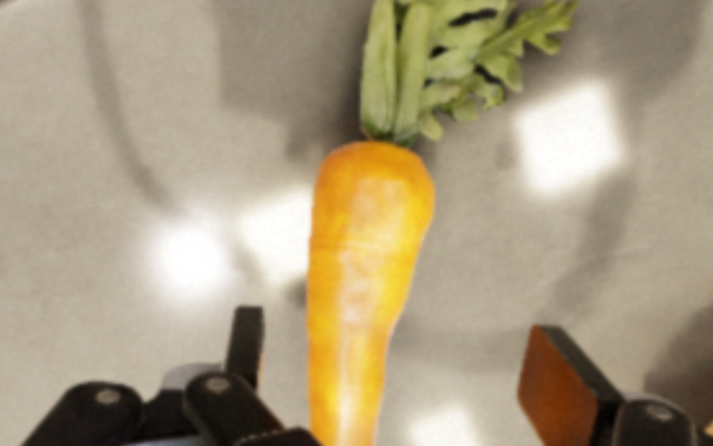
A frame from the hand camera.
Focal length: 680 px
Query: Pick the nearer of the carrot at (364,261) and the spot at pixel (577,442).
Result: the spot at pixel (577,442)
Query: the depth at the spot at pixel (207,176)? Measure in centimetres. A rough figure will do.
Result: about 24 centimetres
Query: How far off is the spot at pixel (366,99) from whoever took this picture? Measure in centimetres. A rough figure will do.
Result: about 22 centimetres
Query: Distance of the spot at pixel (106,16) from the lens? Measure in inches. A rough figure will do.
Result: about 9 inches
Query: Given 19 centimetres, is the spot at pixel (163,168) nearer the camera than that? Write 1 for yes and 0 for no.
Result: 0
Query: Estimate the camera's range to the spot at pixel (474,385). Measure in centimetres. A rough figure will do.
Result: about 28 centimetres
